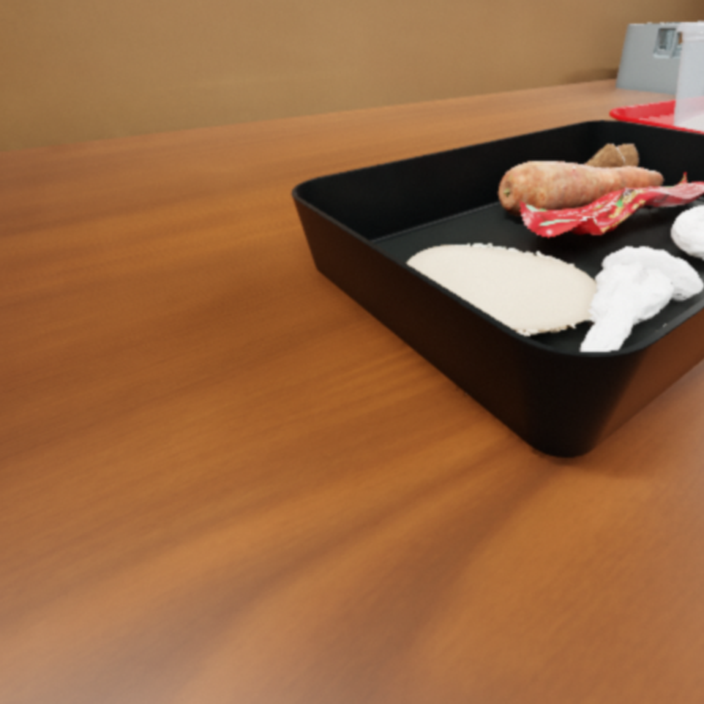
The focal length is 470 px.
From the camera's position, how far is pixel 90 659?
0.121 meters

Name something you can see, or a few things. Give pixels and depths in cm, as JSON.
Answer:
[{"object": "white crumpled tissue", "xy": [646, 277], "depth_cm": 17.6}, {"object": "red wrapper", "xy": [589, 223], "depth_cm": 19.5}]

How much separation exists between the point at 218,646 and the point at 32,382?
0.434 ft

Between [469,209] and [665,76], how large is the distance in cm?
64.8

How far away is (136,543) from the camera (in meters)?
0.140

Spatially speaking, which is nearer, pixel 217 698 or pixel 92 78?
pixel 217 698

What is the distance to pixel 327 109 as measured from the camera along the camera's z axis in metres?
0.624

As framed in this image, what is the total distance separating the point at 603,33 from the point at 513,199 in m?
0.800

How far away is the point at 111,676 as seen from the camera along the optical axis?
117 millimetres

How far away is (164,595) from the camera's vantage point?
128mm

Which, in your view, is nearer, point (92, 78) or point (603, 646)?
point (603, 646)

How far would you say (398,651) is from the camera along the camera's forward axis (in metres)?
0.108

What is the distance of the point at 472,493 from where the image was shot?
0.133 meters

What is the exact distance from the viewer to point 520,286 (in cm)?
20.3

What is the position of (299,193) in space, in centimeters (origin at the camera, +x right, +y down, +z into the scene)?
(-2.2, -8.1, 22.7)

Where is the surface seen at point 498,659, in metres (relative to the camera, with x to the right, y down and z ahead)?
(0.033, 0.061, 0.103)

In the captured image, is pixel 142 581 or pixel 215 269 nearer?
pixel 142 581

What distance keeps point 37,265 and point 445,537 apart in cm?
26.9
